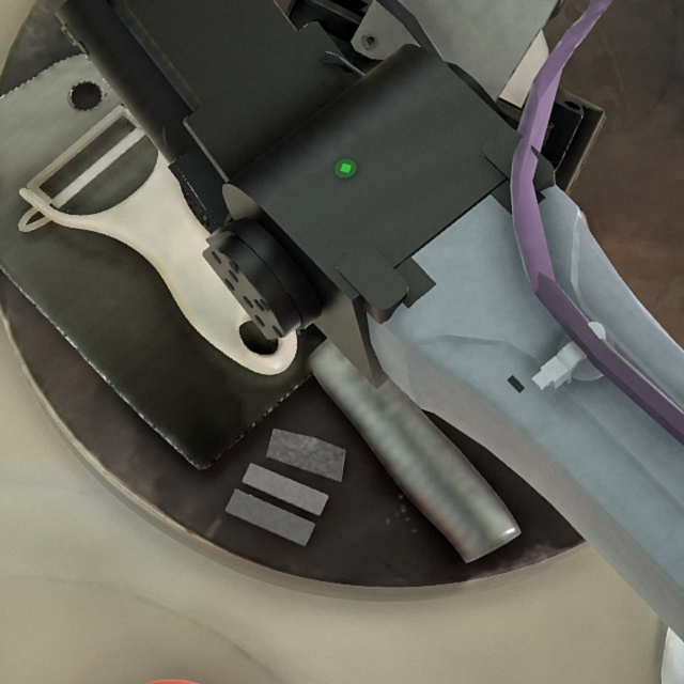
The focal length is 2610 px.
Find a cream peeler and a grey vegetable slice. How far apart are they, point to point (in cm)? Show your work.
Cream peeler: at (204, 299), depth ~ 99.2 cm
Grey vegetable slice: at (260, 516), depth ~ 98.8 cm
Difference in the image plane ~ 8.5 cm
Depth difference = 99.2 - 98.8 = 0.4 cm
Total distance = sqrt(difference in the image plane**2 + depth difference**2) = sqrt(8.5**2 + 0.4**2) = 8.5 cm
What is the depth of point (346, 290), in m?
0.694
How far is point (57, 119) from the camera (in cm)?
102.5
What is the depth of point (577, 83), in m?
1.038
